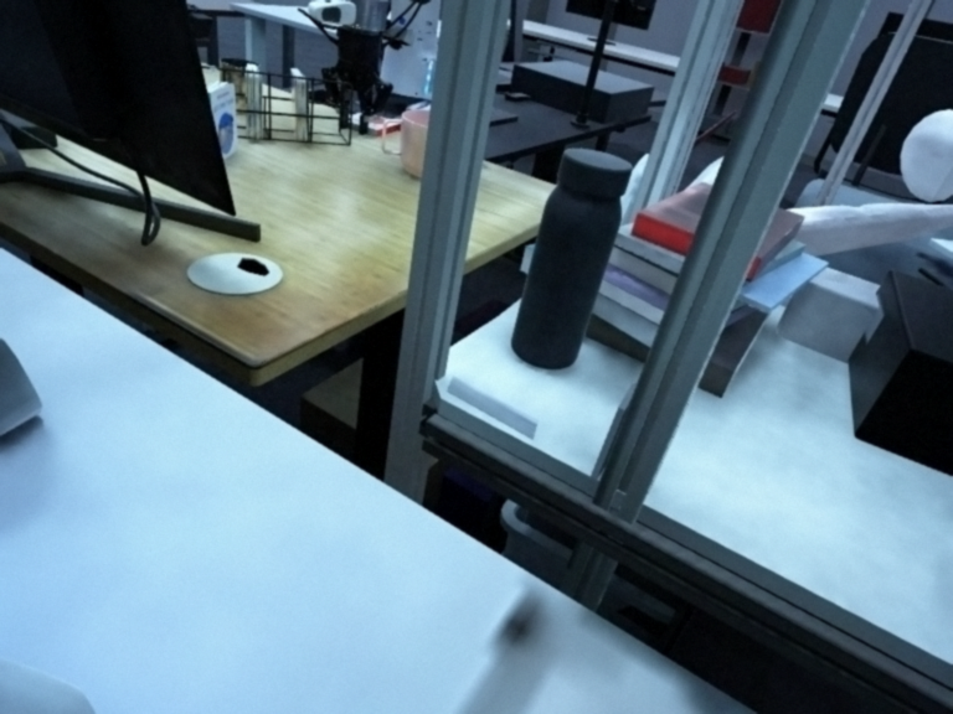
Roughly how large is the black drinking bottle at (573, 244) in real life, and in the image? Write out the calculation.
Actual size ~ 23.1 cm
Opposite edges: (535, 366), (602, 152)
Size in pixels = sqrt((602 - 535)**2 + (366 - 152)**2) = 224 px
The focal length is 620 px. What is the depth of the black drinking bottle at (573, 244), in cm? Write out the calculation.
Depth = focal length * actual size / size in pixels = 620 * 23.1 / 224 = 63.9 cm
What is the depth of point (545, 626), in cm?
27.2
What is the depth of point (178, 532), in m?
0.280
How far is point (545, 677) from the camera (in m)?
0.252
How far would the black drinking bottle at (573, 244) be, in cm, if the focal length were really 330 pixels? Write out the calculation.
Depth = focal length * actual size / size in pixels = 330 * 23.1 / 224 = 34.0 cm
